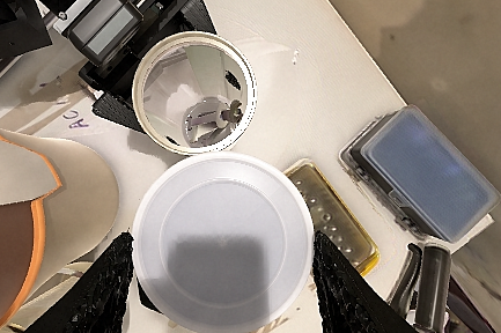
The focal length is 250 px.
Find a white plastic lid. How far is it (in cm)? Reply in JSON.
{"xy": [193, 244], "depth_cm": 12.0}
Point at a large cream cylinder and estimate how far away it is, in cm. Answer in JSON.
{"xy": [14, 176], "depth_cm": 17.0}
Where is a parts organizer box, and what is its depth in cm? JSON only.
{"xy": [442, 185], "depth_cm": 30.0}
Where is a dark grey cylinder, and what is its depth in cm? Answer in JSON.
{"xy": [432, 282], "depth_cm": 30.7}
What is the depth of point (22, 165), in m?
0.183
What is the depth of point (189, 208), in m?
0.120
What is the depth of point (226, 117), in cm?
26.2
